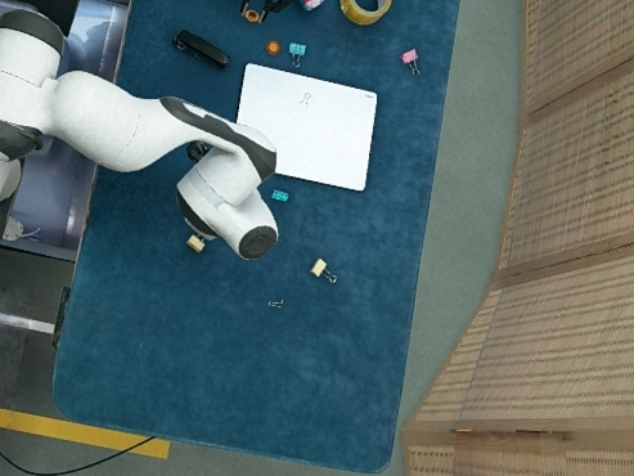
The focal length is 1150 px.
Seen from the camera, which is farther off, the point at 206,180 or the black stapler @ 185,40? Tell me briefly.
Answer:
The black stapler @ 185,40, by depth.
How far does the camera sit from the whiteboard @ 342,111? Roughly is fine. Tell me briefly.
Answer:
Depth: 8 feet.
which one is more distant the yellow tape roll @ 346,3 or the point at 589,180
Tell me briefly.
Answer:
the point at 589,180
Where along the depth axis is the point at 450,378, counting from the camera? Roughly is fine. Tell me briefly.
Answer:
10 feet.
